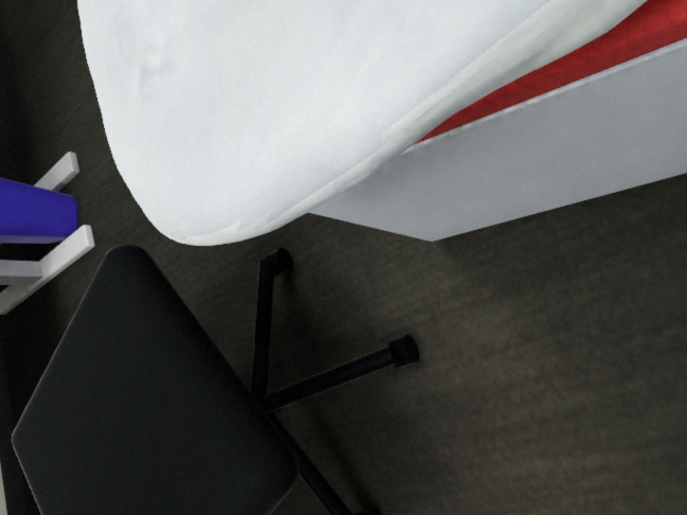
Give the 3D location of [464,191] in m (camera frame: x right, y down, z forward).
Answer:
(0.147, -0.080, 0.560)

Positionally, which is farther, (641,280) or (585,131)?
(641,280)

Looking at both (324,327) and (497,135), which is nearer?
(497,135)

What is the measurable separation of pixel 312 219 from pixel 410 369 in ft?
1.321

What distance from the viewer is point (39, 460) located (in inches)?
30.32

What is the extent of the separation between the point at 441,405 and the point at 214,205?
2.438 feet

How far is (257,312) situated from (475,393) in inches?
18.75

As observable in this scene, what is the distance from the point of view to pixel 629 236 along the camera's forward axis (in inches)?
29.03

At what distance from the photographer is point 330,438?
101.0 cm

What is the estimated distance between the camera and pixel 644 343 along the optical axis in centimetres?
71.8

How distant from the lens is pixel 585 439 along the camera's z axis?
2.465ft

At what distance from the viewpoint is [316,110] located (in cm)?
23.1

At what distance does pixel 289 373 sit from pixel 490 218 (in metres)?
0.594

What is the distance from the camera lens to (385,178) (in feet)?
1.519

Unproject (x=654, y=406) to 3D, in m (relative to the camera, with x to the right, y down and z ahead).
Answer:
(0.481, 0.230, 0.705)

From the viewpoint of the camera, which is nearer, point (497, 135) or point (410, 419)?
point (497, 135)

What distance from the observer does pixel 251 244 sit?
1.164 meters
